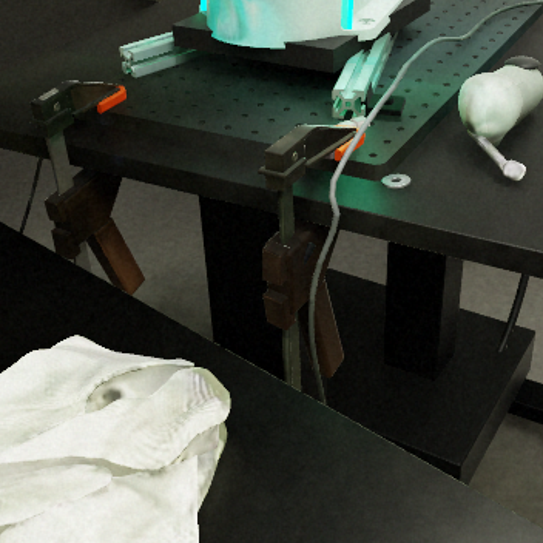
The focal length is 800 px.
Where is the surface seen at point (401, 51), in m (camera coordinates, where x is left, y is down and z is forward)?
(-0.126, -0.213, 0.761)

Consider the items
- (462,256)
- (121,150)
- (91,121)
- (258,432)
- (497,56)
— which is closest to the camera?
(258,432)

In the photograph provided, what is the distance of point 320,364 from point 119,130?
0.260m

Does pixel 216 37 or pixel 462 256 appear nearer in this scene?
pixel 462 256

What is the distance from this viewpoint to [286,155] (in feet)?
1.701

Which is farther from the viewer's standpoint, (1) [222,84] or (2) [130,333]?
(1) [222,84]

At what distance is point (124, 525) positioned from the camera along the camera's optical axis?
409 millimetres

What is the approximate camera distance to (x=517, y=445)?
1440mm

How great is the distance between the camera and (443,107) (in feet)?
2.137

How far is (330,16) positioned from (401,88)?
0.285 feet

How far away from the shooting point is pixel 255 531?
1.392ft

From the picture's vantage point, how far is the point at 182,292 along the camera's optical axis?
1881 millimetres

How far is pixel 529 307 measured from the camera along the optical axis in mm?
1770

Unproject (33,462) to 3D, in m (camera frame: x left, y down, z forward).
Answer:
(0.124, 0.099, 0.419)

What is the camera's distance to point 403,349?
1.310m

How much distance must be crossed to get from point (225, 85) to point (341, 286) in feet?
2.858

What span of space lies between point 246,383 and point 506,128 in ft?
0.869

